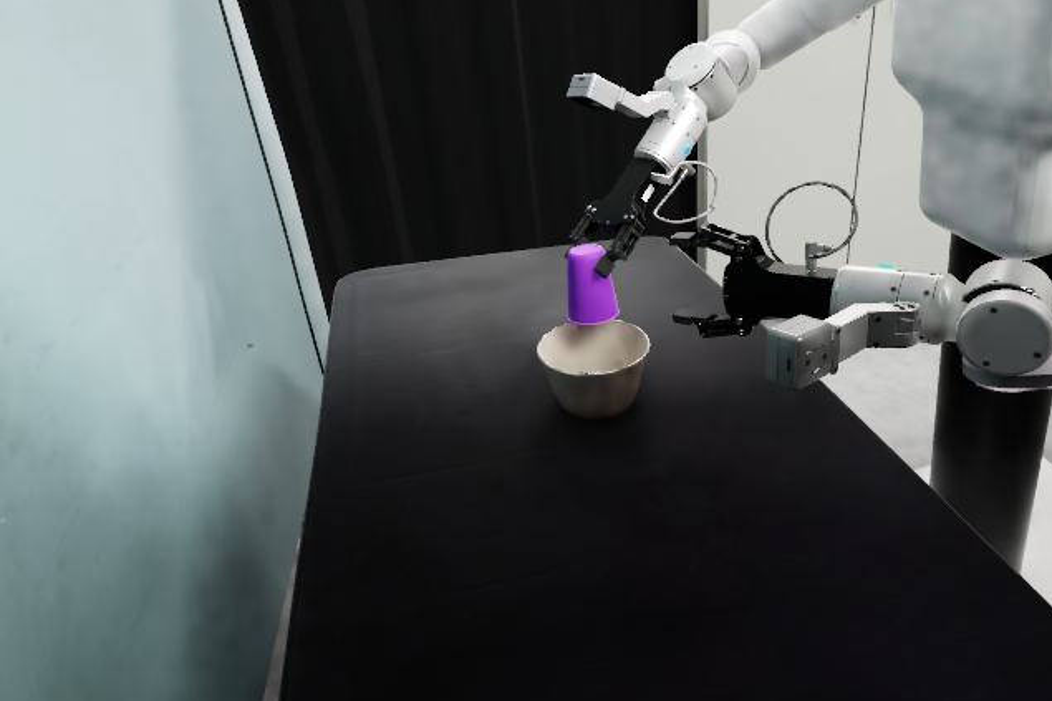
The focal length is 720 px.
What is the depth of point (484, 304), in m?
1.139
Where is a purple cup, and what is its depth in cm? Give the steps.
Pixel: (587, 284)
Edges: (593, 243), (593, 324)
Size in pixels = 324 - 243 = 81 px
Physical size: about 9.6 cm
Distance = focal length * physical size / size in pixels = 720 * 9.6 / 81 = 85.3 cm
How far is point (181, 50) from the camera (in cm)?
142.6
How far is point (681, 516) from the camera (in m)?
0.685
